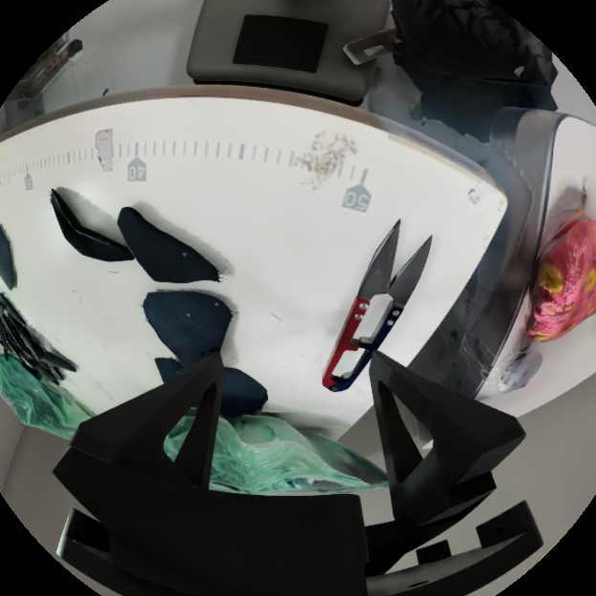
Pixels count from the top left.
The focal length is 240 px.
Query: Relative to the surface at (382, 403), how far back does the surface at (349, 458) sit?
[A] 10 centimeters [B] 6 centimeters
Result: A
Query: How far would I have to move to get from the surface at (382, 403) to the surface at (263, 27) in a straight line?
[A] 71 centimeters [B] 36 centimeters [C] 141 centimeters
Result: A
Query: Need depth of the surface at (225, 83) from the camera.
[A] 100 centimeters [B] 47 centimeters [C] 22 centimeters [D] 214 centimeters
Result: B
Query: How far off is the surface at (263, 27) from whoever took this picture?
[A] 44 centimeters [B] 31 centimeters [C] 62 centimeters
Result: B
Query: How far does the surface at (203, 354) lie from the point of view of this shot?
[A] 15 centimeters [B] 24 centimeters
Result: A
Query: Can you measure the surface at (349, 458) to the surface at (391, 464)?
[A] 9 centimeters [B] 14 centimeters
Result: B
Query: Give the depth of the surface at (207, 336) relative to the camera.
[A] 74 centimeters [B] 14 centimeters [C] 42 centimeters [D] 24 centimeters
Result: B
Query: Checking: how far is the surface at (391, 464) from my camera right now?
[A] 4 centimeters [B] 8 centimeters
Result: B
